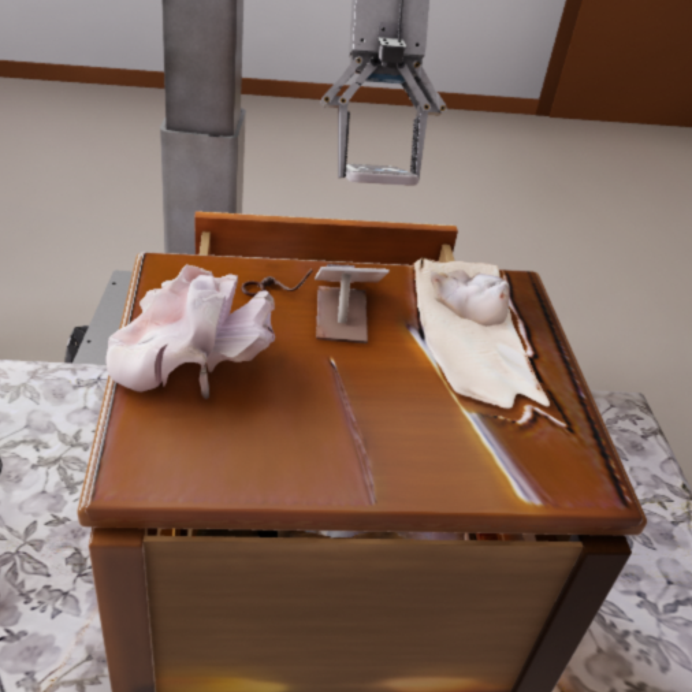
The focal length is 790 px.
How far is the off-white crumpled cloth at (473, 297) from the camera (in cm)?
91.5
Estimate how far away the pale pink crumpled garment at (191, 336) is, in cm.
79.0
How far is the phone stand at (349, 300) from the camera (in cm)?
86.3
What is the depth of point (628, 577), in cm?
126.2
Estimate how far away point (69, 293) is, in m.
2.463
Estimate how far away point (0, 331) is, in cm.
229.1
